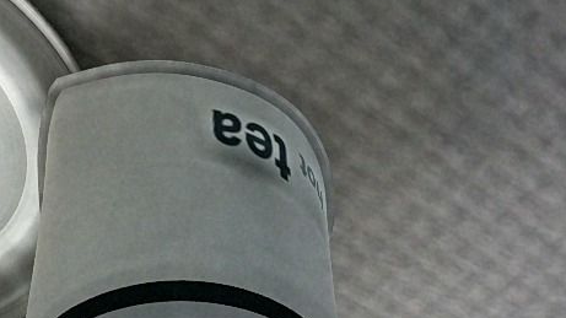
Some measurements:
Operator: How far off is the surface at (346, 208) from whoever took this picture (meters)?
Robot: 0.204 m
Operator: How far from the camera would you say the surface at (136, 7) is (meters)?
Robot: 0.163 m
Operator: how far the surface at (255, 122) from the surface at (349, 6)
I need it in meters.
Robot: 0.059 m
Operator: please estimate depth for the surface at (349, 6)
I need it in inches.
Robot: 6.8 in
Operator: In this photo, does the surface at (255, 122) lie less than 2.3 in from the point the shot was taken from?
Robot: nope
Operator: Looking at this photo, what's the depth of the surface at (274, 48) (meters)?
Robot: 0.175 m
